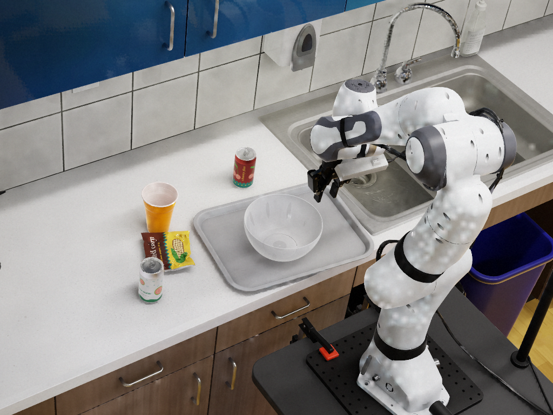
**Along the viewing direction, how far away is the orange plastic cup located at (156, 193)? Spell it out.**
Nine feet

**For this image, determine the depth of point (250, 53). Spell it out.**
Ten feet

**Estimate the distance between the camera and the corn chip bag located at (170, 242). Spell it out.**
Nine feet

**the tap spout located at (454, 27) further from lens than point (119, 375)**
Yes

